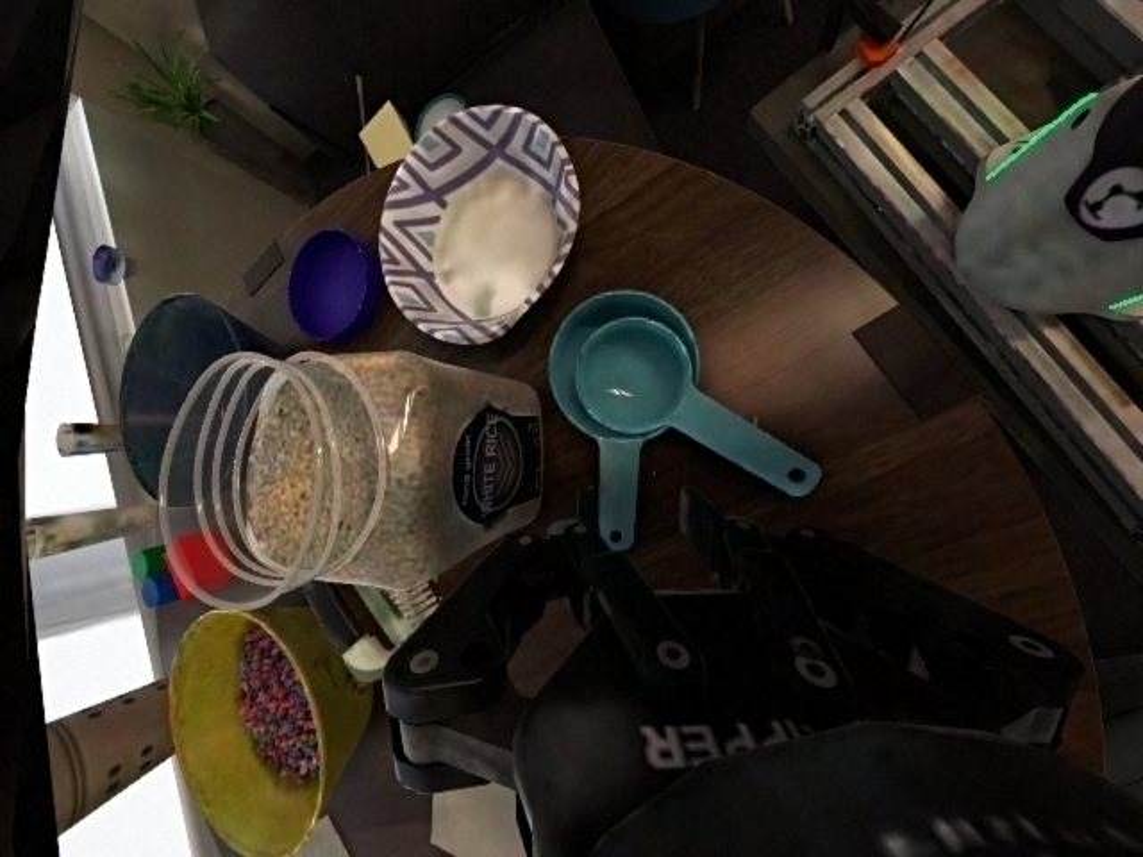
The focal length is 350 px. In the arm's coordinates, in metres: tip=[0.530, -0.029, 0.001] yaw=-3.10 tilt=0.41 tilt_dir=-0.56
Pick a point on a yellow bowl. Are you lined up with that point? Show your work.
Yellow bowl: pixel (211, 761)
Where the gripper would land: (649, 484)
Offset right in the image: about -0.350 m
Offset up in the image: about -0.230 m
Image right, in the arm's axes = (cos(yaw), sin(yaw)) = (cos(-3.10), sin(-3.10)) = (-0.999, -0.042)
Image up, in the arm's axes = (-sin(yaw), cos(yaw)) = (0.042, -0.999)
Move = offset right * image right + offset up * image up = -0.350 * (-0.999, -0.042) + (-0.230) * (0.042, -0.999) = (0.340, 0.244) m
Target = tip + move = (0.530, -0.029) + (0.340, 0.244) = (0.870, 0.215) m
Distance to move = sqrt(0.340^2 + 0.244^2) = 0.418 m
Lined up (within 0.02 m)? 0.418 >= 0.02, so no
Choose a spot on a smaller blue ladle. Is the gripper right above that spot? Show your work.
Smaller blue ladle: pixel (652, 386)
Where the gripper would land: (649, 484)
Offset right in the image: about 0.005 m
Offset up in the image: about 0.062 m
Image right, in the arm's axes = (cos(yaw), sin(yaw)) = (cos(-3.10), sin(-3.10)) = (-0.999, -0.042)
Image up, in the arm's axes = (-sin(yaw), cos(yaw)) = (0.042, -0.999)
Move = offset right * image right + offset up * image up = 0.005 * (-0.999, -0.042) + 0.062 * (0.042, -0.999) = (-0.002, -0.062) m
Target = tip + move = (0.530, -0.029) + (-0.002, -0.062) = (0.528, -0.091) m
Distance to move = sqrt((-0.002)^2 + (-0.062)^2) = 0.062 m
Lined up (within 0.02 m)? 0.062 >= 0.02, so no
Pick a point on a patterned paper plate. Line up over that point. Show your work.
Patterned paper plate: pixel (461, 275)
Where the gripper would land: (649, 484)
Offset right in the image: about -0.138 m
Offset up in the image: about 0.155 m
Image right, in the arm's axes = (cos(yaw), sin(yaw)) = (cos(-3.10), sin(-3.10)) = (-0.999, -0.042)
Image up, in the arm's axes = (-sin(yaw), cos(yaw)) = (0.042, -0.999)
Move = offset right * image right + offset up * image up = -0.138 * (-0.999, -0.042) + 0.155 * (0.042, -0.999) = (0.144, -0.149) m
Target = tip + move = (0.530, -0.029) + (0.144, -0.149) = (0.674, -0.178) m
Distance to move = sqrt(0.144^2 + (-0.149)^2) = 0.207 m
Lined up already (within 0.02 m)? 0.207 >= 0.02, so no
